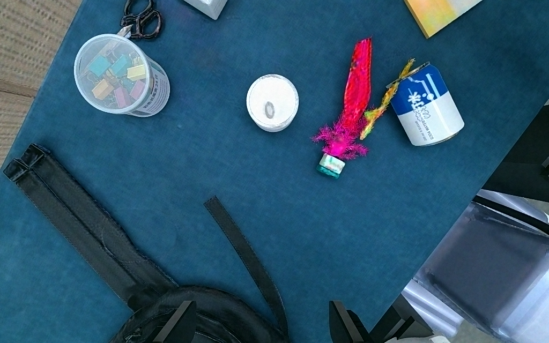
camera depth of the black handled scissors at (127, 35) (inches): 13
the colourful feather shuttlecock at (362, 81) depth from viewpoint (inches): 12
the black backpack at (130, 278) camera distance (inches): 14
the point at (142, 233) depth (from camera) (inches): 14
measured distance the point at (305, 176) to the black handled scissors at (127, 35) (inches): 14
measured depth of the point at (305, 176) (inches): 14
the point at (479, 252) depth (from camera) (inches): 18
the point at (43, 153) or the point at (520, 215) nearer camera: point at (43, 153)
